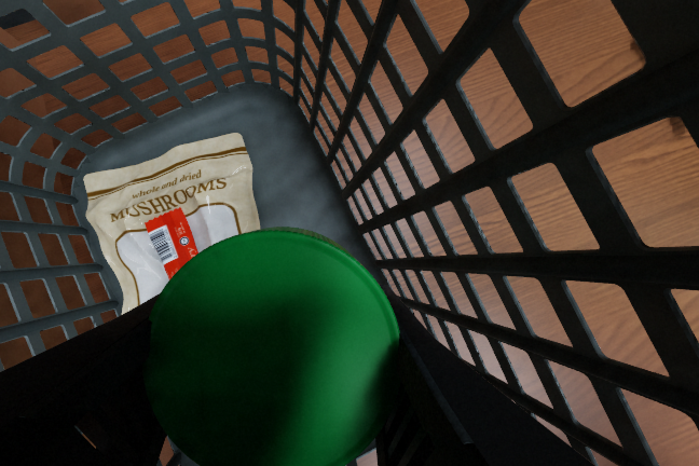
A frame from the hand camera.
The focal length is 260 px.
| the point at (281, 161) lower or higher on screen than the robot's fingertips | higher |
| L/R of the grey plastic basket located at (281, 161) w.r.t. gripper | left |
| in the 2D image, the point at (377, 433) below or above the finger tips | below |
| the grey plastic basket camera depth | 10.3 inches |
